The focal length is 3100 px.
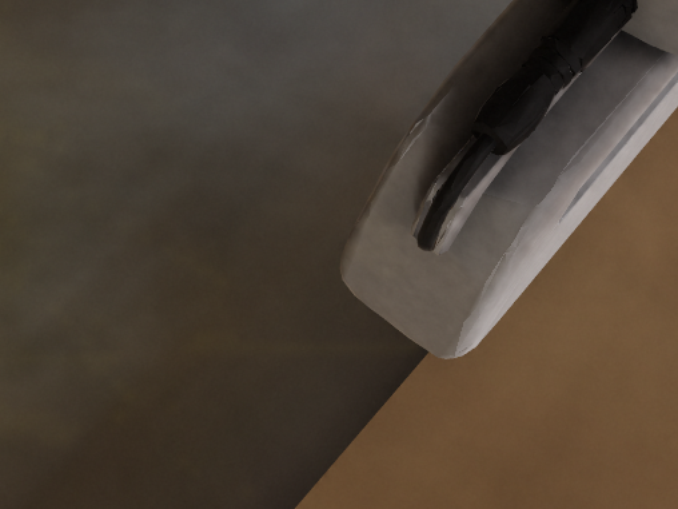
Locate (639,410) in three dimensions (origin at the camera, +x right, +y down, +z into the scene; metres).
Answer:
(0.073, 0.038, 0.748)

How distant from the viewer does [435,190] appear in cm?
63.2

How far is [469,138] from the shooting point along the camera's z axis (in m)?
0.644

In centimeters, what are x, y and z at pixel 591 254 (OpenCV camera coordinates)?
(6.2, 0.0, 76.2)

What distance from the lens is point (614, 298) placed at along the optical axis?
2.487 ft

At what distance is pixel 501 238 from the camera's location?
64.8 cm

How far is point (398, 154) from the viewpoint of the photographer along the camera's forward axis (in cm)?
65.2

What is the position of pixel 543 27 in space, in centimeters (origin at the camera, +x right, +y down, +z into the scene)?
(4.3, -4.8, 65.5)

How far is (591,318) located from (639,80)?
0.113 metres

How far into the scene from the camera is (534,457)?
738 mm

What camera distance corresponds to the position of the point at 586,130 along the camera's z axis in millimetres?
647

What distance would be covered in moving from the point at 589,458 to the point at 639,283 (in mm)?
48

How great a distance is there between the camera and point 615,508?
2.418 feet

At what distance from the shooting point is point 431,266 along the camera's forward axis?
0.667 m

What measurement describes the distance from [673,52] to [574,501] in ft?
0.429

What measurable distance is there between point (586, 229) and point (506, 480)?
70 mm
